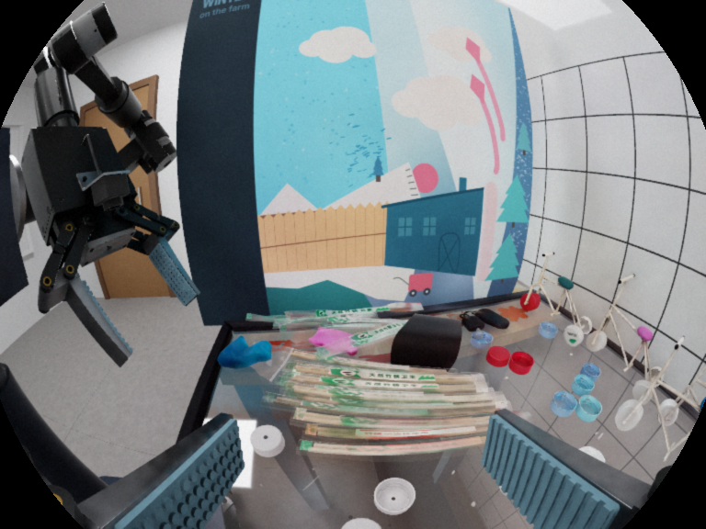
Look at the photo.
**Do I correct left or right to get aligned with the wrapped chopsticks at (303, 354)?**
left

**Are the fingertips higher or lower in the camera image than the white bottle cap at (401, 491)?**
higher

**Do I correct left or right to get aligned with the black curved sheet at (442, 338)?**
right

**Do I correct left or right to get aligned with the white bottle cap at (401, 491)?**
right

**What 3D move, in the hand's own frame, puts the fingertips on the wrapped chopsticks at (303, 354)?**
6.5 cm left, 1.9 cm down, 22.6 cm forward

